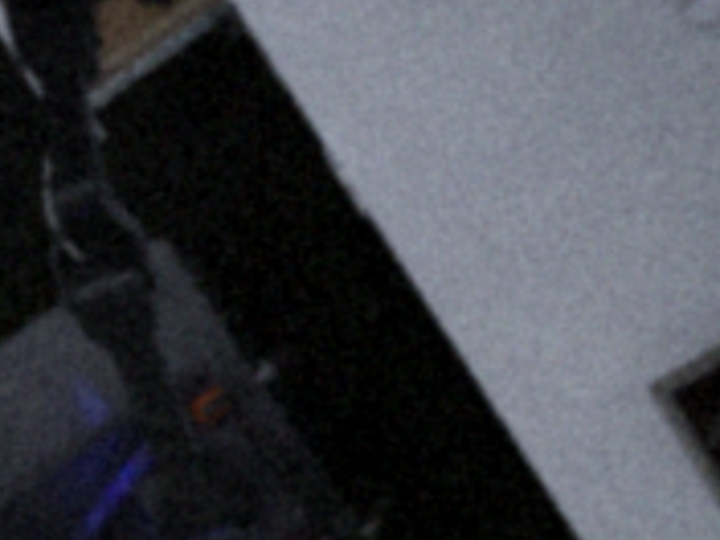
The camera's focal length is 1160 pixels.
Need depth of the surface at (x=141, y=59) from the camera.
1.3 m
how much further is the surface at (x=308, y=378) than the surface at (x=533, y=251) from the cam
0.8 m
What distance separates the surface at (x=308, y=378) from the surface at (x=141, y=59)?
0.9 m
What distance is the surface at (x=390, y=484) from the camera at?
2.1 m
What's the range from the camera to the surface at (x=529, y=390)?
1.2 m
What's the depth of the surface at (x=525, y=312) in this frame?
1.2 m
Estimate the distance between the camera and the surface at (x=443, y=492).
2.1 m
